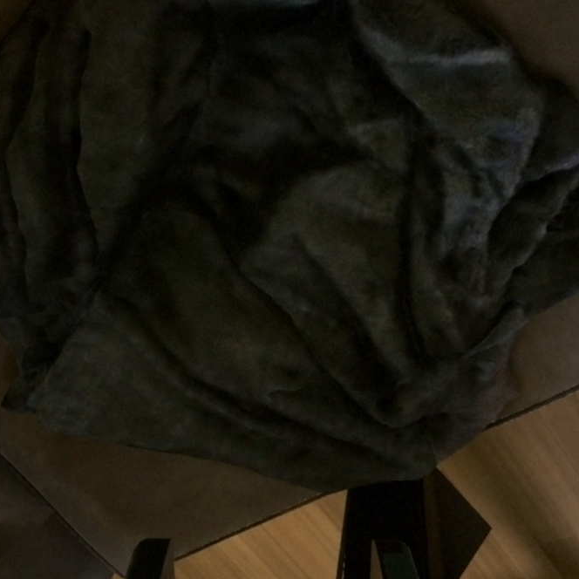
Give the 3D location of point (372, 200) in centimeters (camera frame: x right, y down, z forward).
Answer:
(7.2, -7.8, 46.8)

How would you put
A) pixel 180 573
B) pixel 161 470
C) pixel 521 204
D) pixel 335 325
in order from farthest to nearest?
pixel 180 573 > pixel 161 470 > pixel 335 325 > pixel 521 204

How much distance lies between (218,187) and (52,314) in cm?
24.4

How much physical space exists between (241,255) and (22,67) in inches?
9.06

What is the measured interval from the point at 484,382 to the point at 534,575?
1.096 metres

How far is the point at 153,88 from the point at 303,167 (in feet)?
0.455

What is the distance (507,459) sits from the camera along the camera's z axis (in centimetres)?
121.4

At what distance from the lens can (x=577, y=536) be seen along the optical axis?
1.281 meters

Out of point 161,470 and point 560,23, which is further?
point 161,470

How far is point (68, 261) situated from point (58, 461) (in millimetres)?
376

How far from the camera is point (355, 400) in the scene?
1.771ft

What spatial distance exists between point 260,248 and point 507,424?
36.36 inches

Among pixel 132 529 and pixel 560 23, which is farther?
pixel 132 529

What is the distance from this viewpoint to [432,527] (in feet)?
2.007

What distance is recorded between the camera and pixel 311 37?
0.451 metres

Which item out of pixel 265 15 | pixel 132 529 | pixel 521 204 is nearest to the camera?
pixel 265 15

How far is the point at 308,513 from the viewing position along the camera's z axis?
139.4 centimetres

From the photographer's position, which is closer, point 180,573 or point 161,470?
point 161,470

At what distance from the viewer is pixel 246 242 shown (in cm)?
48.3

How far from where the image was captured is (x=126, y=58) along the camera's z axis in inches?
14.76

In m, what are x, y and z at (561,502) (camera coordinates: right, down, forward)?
(0.613, 0.481, 1.244)

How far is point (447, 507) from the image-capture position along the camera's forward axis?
76.8cm

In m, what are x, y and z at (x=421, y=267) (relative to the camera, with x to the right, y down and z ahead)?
(0.113, -0.019, 0.464)
